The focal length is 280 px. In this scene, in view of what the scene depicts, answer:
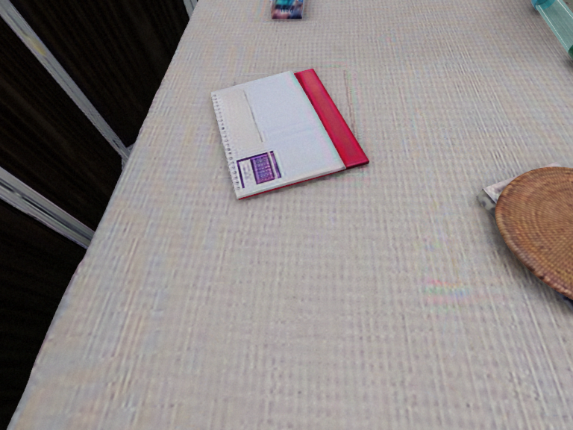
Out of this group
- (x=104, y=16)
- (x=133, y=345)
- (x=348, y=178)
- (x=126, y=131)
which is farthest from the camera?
(x=126, y=131)

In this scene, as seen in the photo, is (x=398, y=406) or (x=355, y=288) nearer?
(x=398, y=406)

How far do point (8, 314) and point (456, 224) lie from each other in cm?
83.9

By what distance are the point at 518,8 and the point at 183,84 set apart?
2.038 ft

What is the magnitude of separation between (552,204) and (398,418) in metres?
0.26

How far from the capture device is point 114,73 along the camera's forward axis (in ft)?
3.58

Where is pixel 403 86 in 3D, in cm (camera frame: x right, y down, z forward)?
(17.9, -19.8, 43.4)

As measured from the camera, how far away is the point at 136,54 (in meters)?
1.10

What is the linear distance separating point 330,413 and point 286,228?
178mm

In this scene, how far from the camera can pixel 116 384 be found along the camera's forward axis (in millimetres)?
258

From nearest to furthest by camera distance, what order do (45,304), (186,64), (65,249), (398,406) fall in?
(398,406)
(186,64)
(45,304)
(65,249)

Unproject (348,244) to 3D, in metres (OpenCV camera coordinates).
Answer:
(0.068, 0.032, 0.310)

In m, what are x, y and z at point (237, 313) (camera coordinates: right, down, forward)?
(-0.049, 0.099, 0.282)

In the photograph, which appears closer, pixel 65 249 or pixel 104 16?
pixel 65 249

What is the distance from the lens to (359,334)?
264 mm

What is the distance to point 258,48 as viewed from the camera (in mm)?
517

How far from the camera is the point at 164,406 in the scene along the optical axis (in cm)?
24.7

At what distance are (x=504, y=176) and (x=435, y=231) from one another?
120 millimetres

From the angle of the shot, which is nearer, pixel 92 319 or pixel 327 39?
pixel 92 319

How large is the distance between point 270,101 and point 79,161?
84.8cm

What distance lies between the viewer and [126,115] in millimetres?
1222

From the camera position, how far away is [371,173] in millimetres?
356

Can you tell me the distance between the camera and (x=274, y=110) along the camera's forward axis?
0.41 meters
